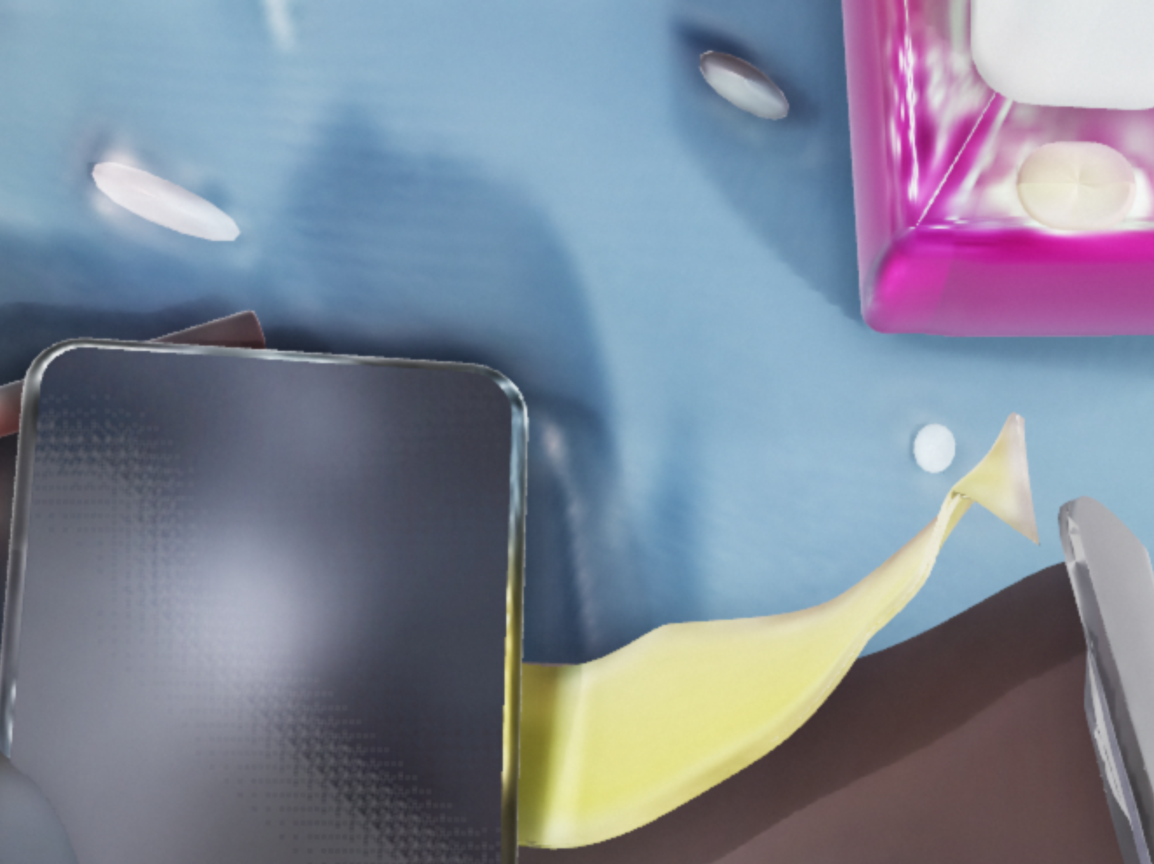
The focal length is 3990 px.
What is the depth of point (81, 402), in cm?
53.0
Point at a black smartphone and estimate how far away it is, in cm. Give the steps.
Pixel: (170, 568)
Edge pixels: (68, 838), (516, 849)
Apparent span = √((516 − 68)² + (849 − 838)²) = 448 px
Physical span ≈ 5.7 cm
Distance from the camera = focal length × physical span / apparent span = 3990 × 5.7 / 448 = 50.8 cm
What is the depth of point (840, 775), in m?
0.511
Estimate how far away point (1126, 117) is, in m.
0.525
